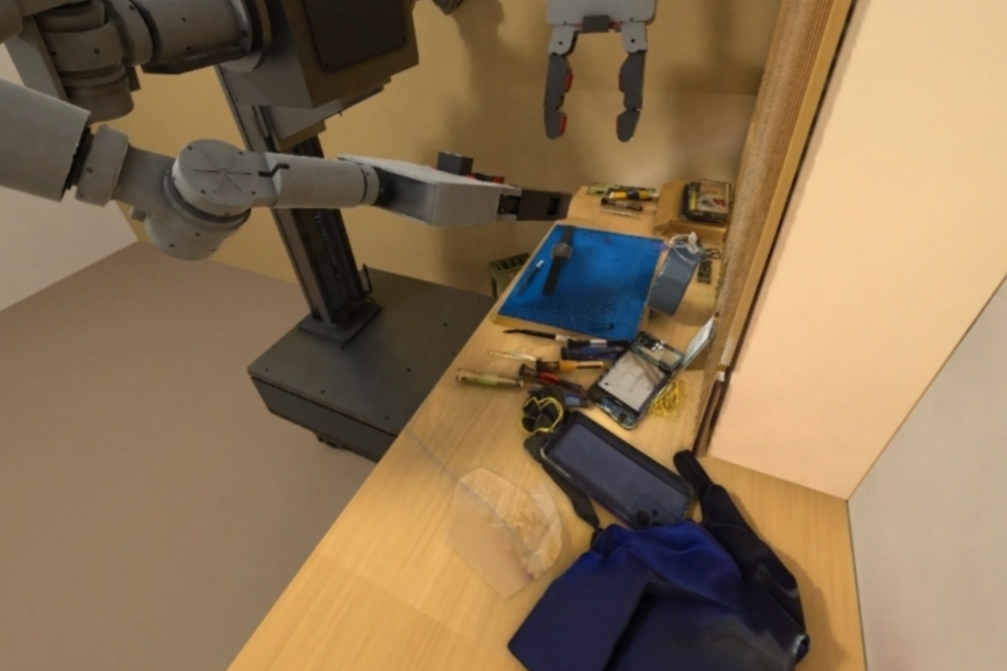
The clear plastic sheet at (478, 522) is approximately 137 mm in width.
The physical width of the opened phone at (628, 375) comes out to 77 mm.
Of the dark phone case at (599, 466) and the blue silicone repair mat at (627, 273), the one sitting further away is the blue silicone repair mat.
